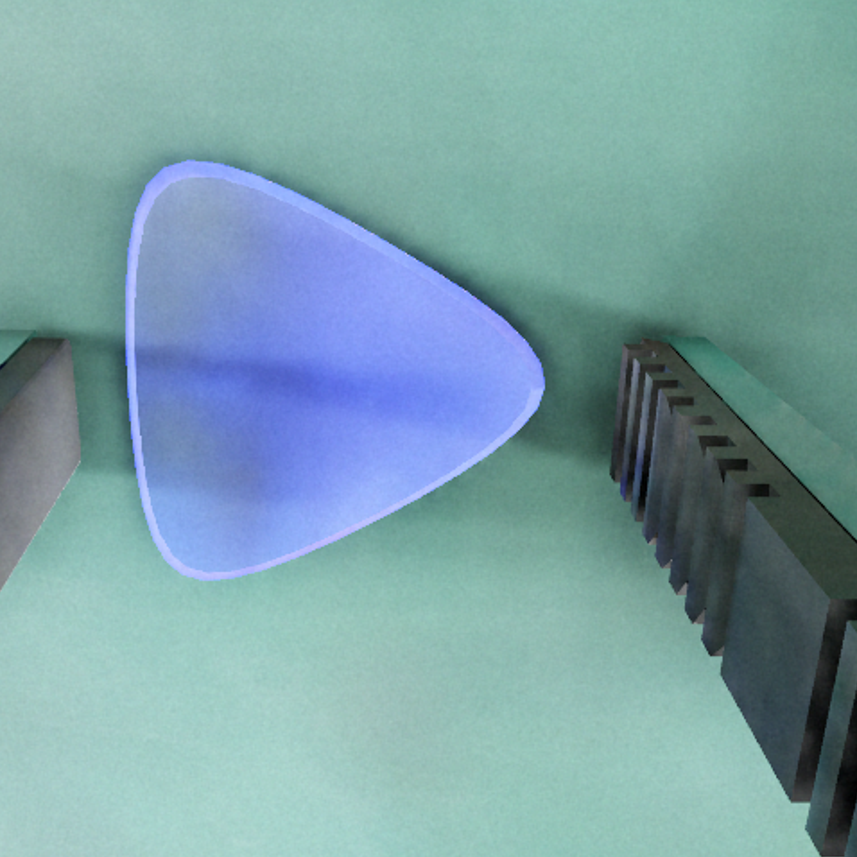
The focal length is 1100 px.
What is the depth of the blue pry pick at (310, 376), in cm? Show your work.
Physical span ≈ 3.4 cm
Endpoints: (209, 163), (379, 519)
Apparent span = √((379 - 209)² + (519 - 163)²) = 395 px
Depth = focal length · physical span / apparent span = 1100 · 3.4 / 395 = 9.5 cm
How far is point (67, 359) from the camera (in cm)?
9.3
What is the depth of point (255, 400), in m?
0.094
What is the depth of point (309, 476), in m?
0.097
